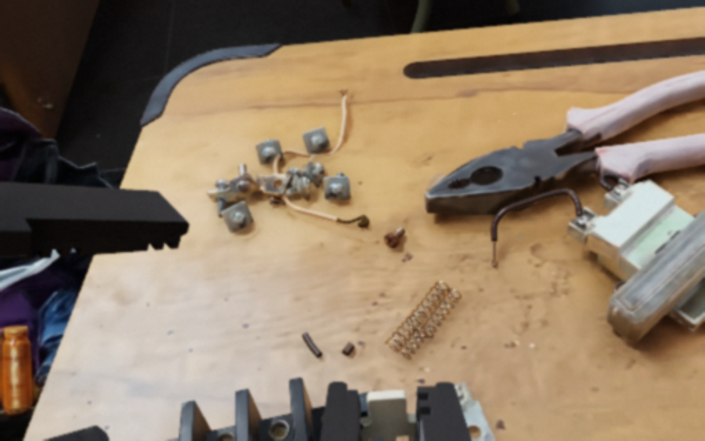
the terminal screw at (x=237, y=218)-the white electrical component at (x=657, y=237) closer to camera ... The white electrical component
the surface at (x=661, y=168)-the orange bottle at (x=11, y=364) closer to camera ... The surface at (x=661, y=168)
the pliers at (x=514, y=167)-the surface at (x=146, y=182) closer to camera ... The pliers at (x=514, y=167)
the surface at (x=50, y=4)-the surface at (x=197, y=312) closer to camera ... The surface at (x=197, y=312)
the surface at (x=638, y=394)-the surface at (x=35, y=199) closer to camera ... The surface at (x=35, y=199)
